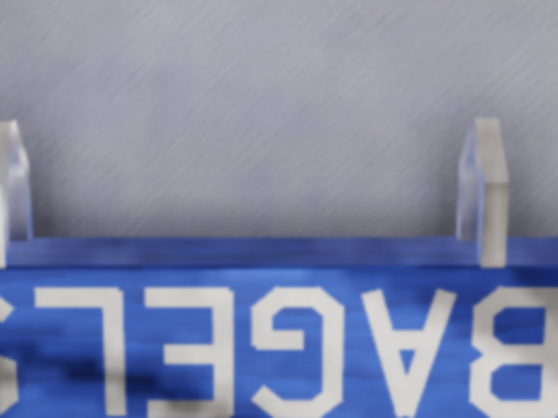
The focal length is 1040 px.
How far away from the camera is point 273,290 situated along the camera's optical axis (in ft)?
0.371

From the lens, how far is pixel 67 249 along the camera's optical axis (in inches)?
4.70

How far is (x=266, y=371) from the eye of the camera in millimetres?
115

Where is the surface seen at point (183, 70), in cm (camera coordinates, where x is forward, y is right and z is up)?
(13.6, -1.3, 1.8)

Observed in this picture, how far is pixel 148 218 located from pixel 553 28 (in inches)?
2.31

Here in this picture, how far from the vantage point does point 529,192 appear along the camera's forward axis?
0.141 m

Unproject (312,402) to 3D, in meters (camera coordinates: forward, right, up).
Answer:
(0.116, 0.004, -0.021)

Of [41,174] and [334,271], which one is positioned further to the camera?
[41,174]

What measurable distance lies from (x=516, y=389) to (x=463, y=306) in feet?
0.037

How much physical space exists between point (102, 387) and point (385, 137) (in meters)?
0.051

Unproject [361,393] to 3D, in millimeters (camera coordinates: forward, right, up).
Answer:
(116, 9, -20)

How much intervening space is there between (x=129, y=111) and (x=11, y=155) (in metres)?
0.025

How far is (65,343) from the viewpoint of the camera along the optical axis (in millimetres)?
114

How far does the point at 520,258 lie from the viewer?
0.116m

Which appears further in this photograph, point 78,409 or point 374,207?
point 374,207

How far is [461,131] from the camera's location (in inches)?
5.47

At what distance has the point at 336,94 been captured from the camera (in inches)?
5.41

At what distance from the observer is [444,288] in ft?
0.372

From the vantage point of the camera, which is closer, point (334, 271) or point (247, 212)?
point (334, 271)
